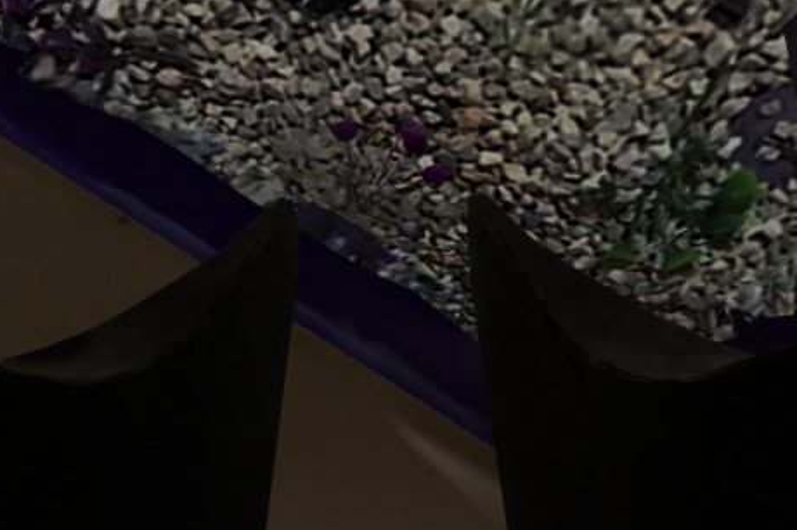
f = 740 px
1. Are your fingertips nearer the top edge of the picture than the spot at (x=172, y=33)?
No.
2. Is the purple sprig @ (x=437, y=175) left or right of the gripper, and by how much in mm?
14 millimetres to the right.
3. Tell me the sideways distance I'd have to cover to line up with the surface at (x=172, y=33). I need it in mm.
45 millimetres to the left.
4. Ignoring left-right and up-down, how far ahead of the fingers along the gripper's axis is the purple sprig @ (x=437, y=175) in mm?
19 millimetres.
